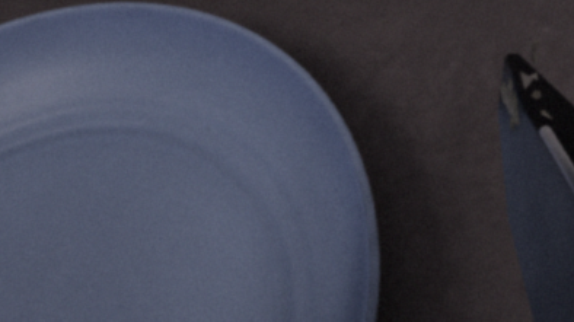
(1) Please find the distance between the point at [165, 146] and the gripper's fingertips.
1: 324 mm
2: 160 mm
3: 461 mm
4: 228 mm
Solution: 2
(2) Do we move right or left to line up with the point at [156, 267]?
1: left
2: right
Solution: 1
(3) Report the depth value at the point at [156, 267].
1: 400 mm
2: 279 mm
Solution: 2
